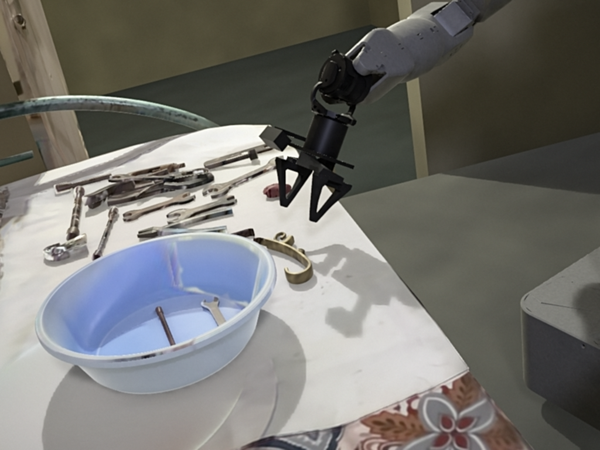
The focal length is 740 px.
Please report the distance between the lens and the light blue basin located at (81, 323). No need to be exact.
The camera is 1.0 m from the light blue basin located at (81, 323).

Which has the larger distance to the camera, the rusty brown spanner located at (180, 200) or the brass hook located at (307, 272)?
The rusty brown spanner lies farther out.

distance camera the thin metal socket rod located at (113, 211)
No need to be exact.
About 1.4 m from the camera.

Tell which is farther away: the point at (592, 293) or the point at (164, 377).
I'd go with the point at (592, 293).

